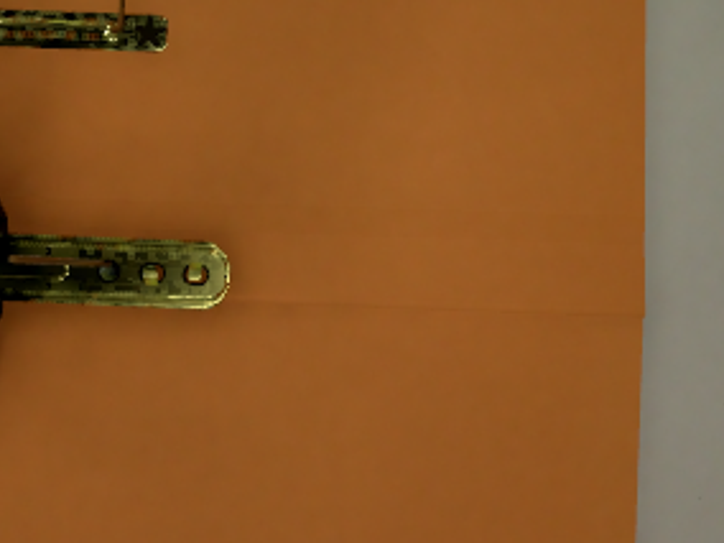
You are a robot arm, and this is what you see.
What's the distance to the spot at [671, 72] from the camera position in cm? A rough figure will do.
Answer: 21 cm.
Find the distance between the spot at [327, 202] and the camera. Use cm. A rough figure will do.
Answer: I'd estimate 21 cm.
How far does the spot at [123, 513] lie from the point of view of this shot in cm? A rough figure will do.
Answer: Depth: 20 cm.
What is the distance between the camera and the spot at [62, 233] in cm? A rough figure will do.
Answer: Maybe 20 cm.
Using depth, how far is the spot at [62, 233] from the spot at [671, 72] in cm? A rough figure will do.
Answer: Roughly 16 cm in a straight line.
